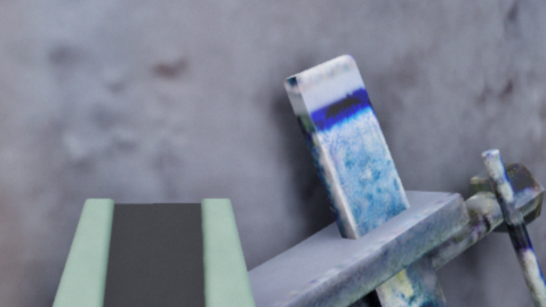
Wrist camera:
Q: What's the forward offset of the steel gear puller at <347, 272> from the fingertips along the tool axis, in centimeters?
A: 1.0 centimeters
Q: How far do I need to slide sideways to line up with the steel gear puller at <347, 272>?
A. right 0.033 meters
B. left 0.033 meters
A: A.
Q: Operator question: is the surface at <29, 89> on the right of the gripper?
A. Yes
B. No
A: B.
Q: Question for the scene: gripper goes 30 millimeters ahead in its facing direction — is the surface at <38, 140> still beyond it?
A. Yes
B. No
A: B.
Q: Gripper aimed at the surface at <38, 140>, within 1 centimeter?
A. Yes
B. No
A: B.
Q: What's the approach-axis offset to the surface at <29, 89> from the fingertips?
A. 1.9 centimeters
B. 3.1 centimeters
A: A.
